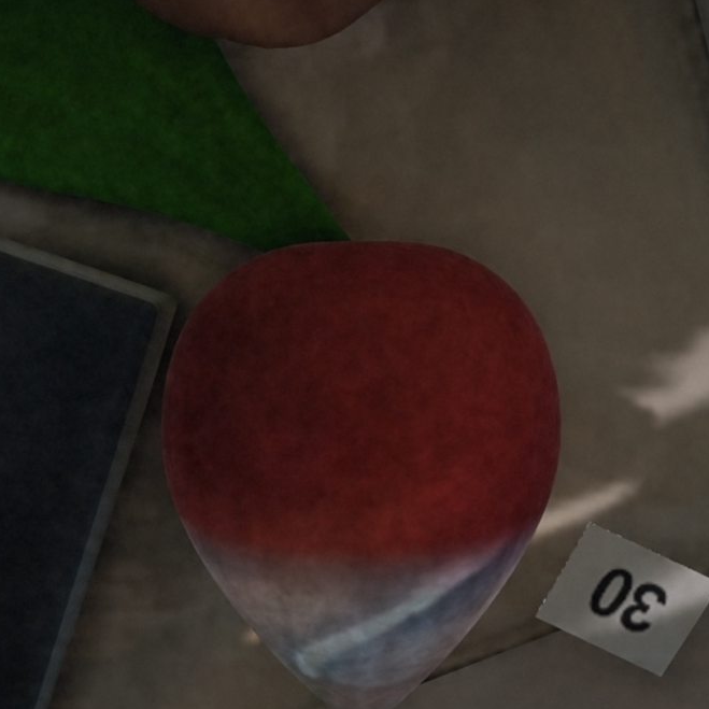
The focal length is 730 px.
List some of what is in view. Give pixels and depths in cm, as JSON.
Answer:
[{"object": "plush radish", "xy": [352, 402], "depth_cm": 10.4}]

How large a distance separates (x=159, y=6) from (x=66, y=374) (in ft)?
0.230

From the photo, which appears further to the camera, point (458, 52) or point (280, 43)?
point (458, 52)

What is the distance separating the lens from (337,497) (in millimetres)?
105

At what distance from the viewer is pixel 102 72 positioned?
0.146 m

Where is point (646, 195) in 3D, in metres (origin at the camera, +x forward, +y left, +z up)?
(0.176, -0.071, 0.039)

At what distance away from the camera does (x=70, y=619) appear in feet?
0.538

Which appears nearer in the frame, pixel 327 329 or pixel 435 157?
pixel 327 329

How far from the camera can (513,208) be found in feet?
0.571

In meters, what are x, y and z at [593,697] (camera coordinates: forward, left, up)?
(0.162, -0.053, -0.075)

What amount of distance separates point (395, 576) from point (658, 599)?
0.060 m

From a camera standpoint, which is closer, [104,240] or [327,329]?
[327,329]

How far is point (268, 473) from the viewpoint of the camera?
107 millimetres

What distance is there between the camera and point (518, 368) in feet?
0.374

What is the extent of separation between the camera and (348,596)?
111 millimetres

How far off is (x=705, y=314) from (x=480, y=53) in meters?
0.085

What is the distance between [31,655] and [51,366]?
6.0 cm

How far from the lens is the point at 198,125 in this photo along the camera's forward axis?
145 millimetres
